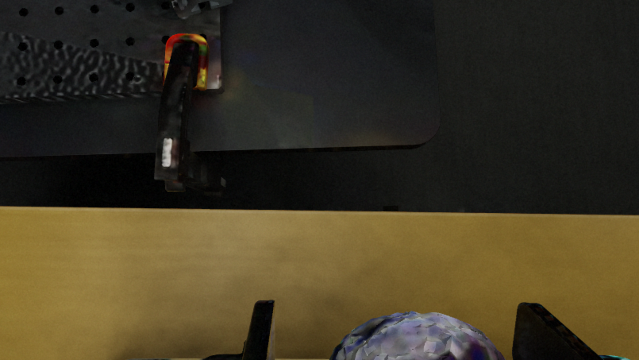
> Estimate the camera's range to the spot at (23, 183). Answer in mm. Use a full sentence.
The spot at (23, 183) lies at roughly 1056 mm from the camera.
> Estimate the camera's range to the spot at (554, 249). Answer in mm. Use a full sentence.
The spot at (554, 249) lies at roughly 330 mm from the camera.
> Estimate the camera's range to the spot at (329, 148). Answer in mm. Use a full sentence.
The spot at (329, 148) lies at roughly 335 mm from the camera.
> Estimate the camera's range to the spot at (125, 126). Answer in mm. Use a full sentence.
The spot at (125, 126) lies at roughly 331 mm from the camera.
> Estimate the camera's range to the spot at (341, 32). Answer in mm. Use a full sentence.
The spot at (341, 32) lies at roughly 344 mm from the camera.
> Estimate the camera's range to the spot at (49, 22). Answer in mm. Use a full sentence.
The spot at (49, 22) lies at roughly 326 mm from the camera.
